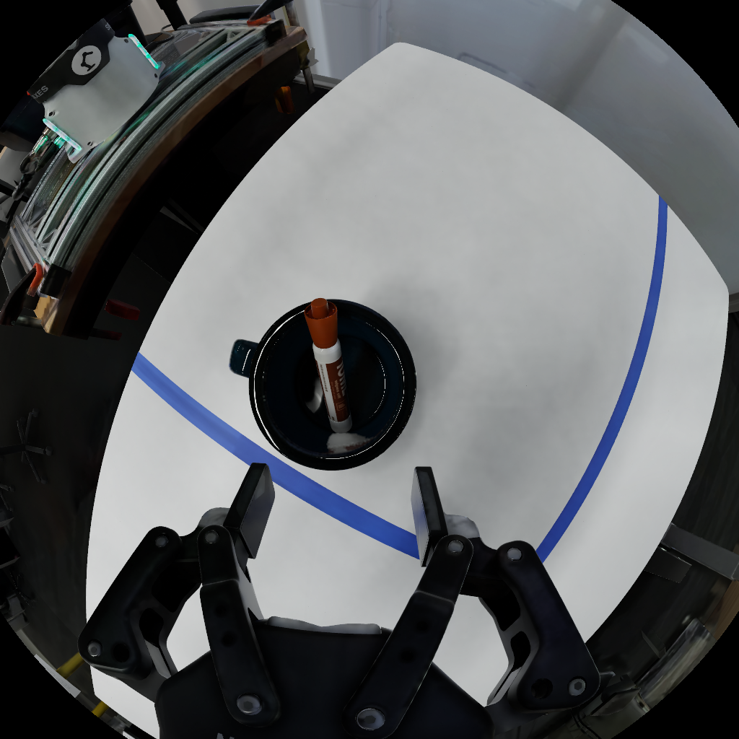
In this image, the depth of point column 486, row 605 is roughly 3.0 in.
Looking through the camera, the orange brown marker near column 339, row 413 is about 8.8 in away.
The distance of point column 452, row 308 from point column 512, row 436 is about 5.4 in.
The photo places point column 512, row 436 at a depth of 10.6 in.
